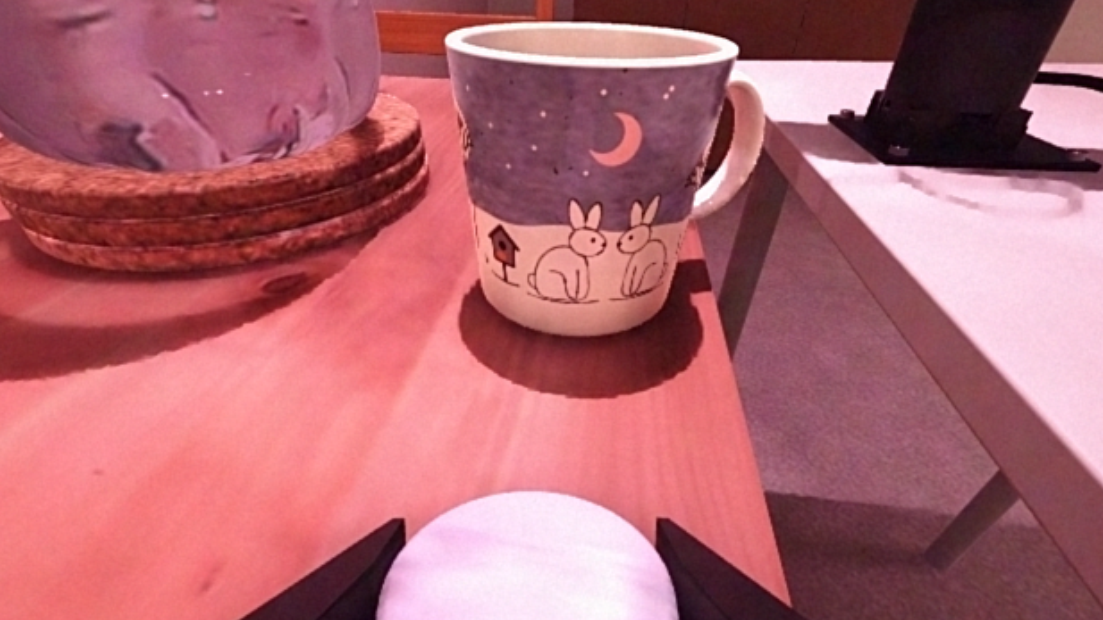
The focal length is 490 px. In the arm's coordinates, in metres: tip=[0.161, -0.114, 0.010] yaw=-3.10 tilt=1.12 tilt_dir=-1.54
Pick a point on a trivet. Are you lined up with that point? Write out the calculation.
Trivet: at (229, 220)
Where the gripper would land, going straight down: (530, 601)
Gap right in the image ~ -0.114 m
Gap up in the image ~ 0.123 m
Image right, in the arm's axes = (cos(yaw), sin(yaw)) = (cos(-3.10), sin(-3.10)) = (-0.999, -0.042)
Image up, in the arm's axes = (-sin(yaw), cos(yaw)) = (0.042, -0.999)
Move = gap right * image right + gap up * image up = -0.114 * (-0.999, -0.042) + 0.123 * (0.042, -0.999) = (0.119, -0.118) m
Goal = tip + move = (0.161, -0.114) + (0.119, -0.118) = (0.280, -0.232) m
Distance to move = sqrt(0.119**2 + (-0.118)**2) = 0.168 m
Lined up (within 0.02 m)? 0.168 >= 0.02, so no
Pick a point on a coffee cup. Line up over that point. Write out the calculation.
Coffee cup: at (612, 199)
Where the gripper would land, going straight down: (530, 601)
Gap right in the image ~ 0.018 m
Gap up in the image ~ 0.077 m
Image right, in the arm's axes = (cos(yaw), sin(yaw)) = (cos(-3.10), sin(-3.10)) = (-0.999, -0.042)
Image up, in the arm's axes = (-sin(yaw), cos(yaw)) = (0.042, -0.999)
Move = gap right * image right + gap up * image up = 0.018 * (-0.999, -0.042) + 0.077 * (0.042, -0.999) = (-0.015, -0.078) m
Goal = tip + move = (0.161, -0.114) + (-0.015, -0.078) = (0.146, -0.192) m
Distance to move = sqrt((-0.015)**2 + (-0.078)**2) = 0.079 m
Already lined up (within 0.02 m)? 0.079 >= 0.02, so no
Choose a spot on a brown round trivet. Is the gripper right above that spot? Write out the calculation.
Brown round trivet: at (304, 243)
Where the gripper would land, going straight down: (530, 601)
Gap right in the image ~ -0.096 m
Gap up in the image ~ 0.134 m
Image right, in the arm's axes = (cos(yaw), sin(yaw)) = (cos(-3.10), sin(-3.10)) = (-0.999, -0.042)
Image up, in the arm's axes = (-sin(yaw), cos(yaw)) = (0.042, -0.999)
Move = gap right * image right + gap up * image up = -0.096 * (-0.999, -0.042) + 0.134 * (0.042, -0.999) = (0.102, -0.130) m
Goal = tip + move = (0.161, -0.114) + (0.102, -0.130) = (0.263, -0.244) m
Distance to move = sqrt(0.102**2 + (-0.130)**2) = 0.165 m
Lined up (within 0.02 m)? 0.165 >= 0.02, so no
